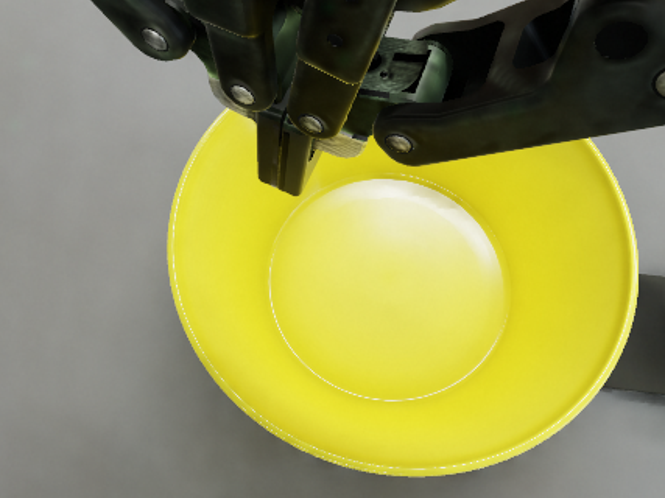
[request] What depth would a depth sensor at the camera report for point (612, 472) in millimeters?
[reply] Around 223 mm
[request] Seen from the camera, which is farther off, point (399, 187) or point (573, 427)?
[reply] Point (399, 187)
[request] Is the distance from the camera to point (550, 123) greater than the distance to point (528, 341)? Answer yes or no.
[reply] No
[request] From the camera's point of view, is point (108, 123) more than 500 mm away? Answer yes or no.
[reply] No
[request] Tell me the distance from the viewpoint to point (539, 13). I need it in millimeters.
[reply] Around 88 mm
[request] dist point (108, 123) to point (573, 427) in millimeters?
[reply] Around 284 mm
